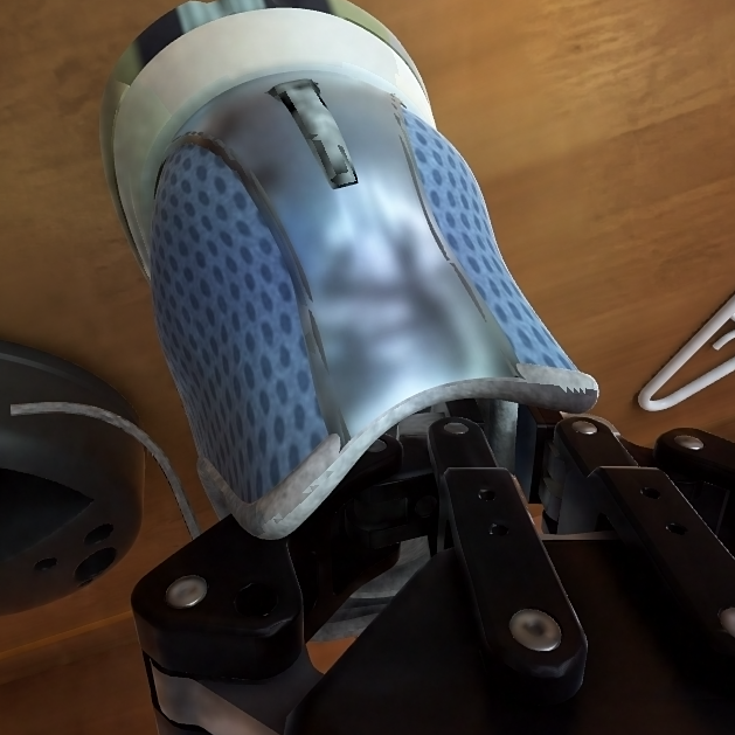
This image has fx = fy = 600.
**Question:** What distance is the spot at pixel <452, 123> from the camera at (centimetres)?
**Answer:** Looks like 23 cm.

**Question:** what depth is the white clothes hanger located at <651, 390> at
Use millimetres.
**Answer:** The white clothes hanger located at <651, 390> sits about 401 mm away.

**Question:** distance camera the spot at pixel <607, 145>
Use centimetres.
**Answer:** I'd say 25 cm.

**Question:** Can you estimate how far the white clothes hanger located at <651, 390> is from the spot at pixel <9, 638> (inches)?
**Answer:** Looks like 21 in.

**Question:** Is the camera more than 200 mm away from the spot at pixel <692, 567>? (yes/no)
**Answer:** No

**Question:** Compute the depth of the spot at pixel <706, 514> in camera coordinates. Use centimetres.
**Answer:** I'd say 13 cm.

